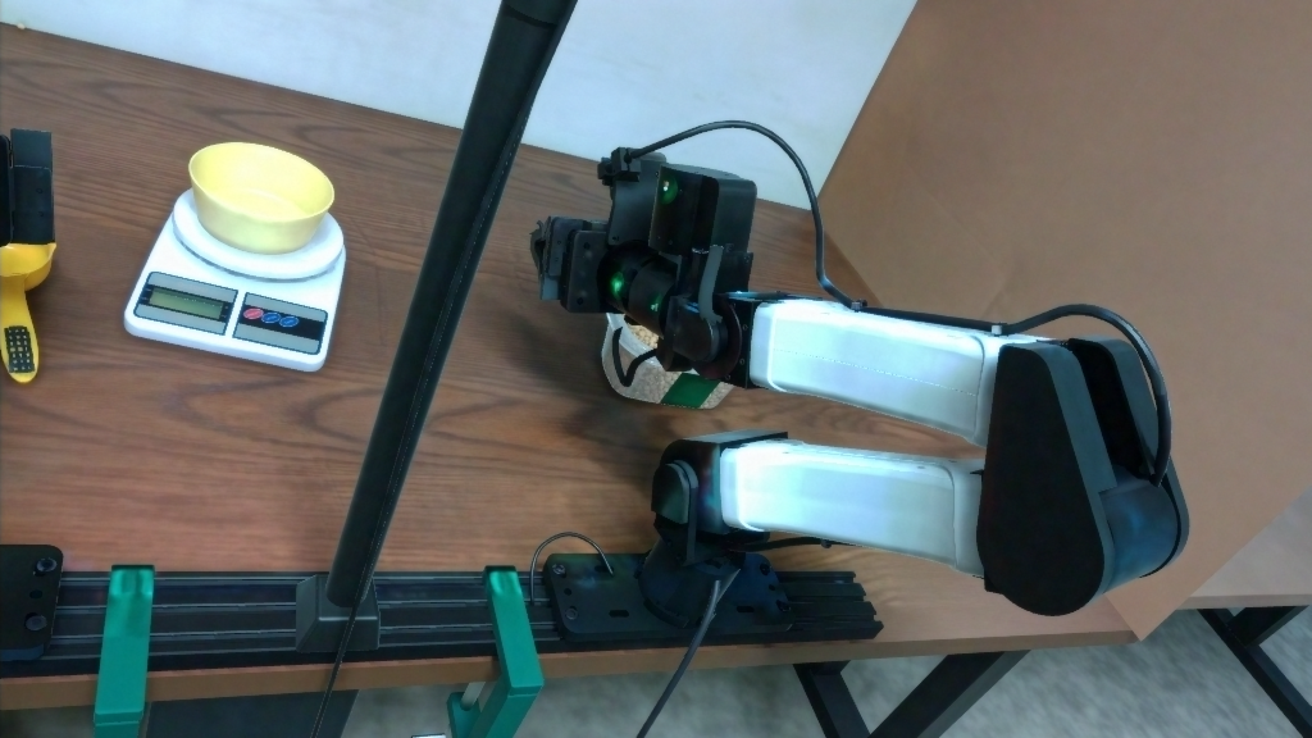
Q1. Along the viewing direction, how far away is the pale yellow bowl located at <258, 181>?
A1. 87.3 centimetres

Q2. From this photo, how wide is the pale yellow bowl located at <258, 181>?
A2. 11.4 centimetres

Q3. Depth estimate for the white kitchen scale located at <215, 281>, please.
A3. 79.2 centimetres

